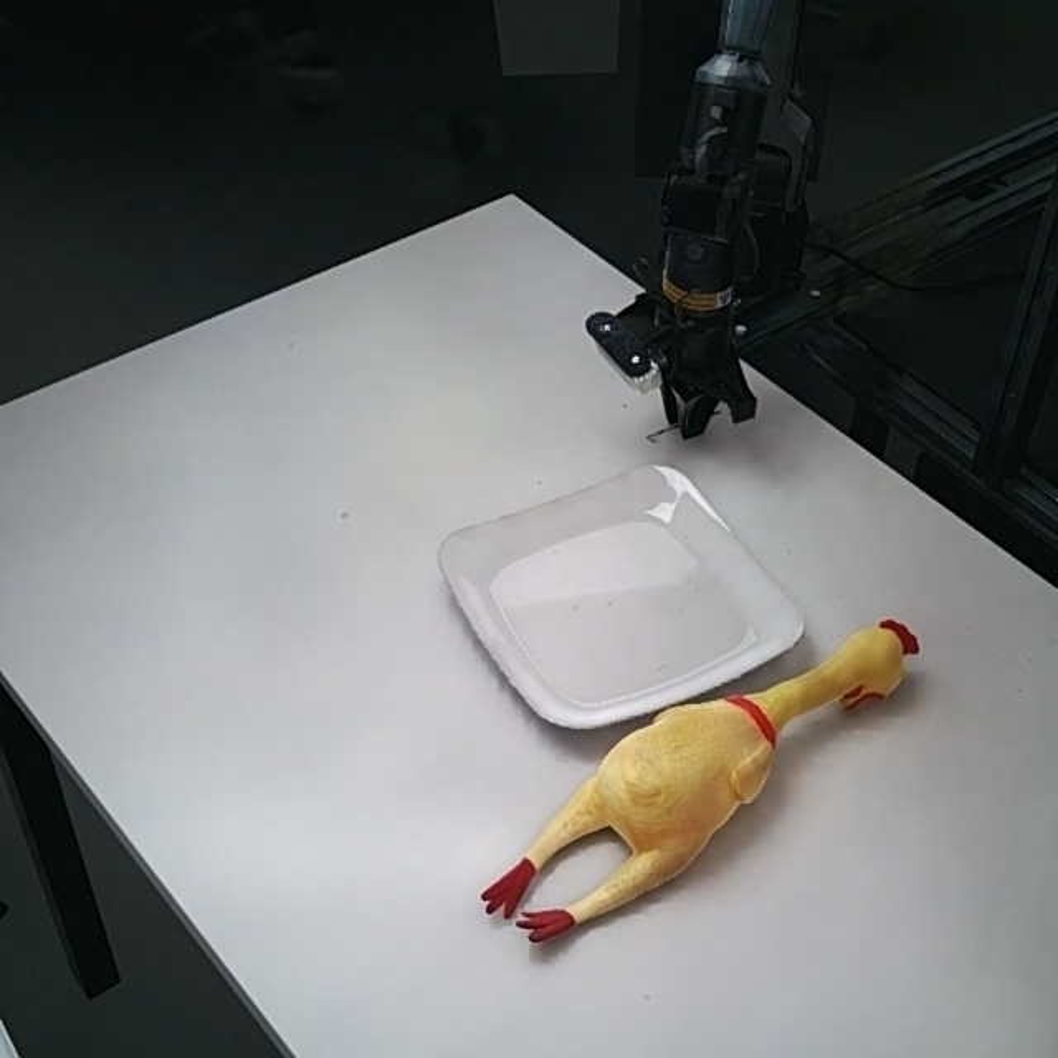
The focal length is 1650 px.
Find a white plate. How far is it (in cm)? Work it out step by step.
Position in the image: (543, 587)
Edges: (482, 646), (750, 553)
Span in the image = sqrt((750 - 482)^2 + (646 - 553)^2) = 284 px
True span: about 23.0 cm
Distance = focal length * true span / span in the image = 1650 * 23.0 / 284 = 133.6 cm
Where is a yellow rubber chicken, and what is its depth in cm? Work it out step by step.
Position in the image: (688, 762)
Edges: (654, 719), (733, 813)
Span in the image = sqrt((733 - 654)^2 + (813 - 719)^2) = 123 px
True span: about 8.4 cm
Distance = focal length * true span / span in the image = 1650 * 8.4 / 123 = 112.7 cm
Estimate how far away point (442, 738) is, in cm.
119.1
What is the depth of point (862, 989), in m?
1.047
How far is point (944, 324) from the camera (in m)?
1.587
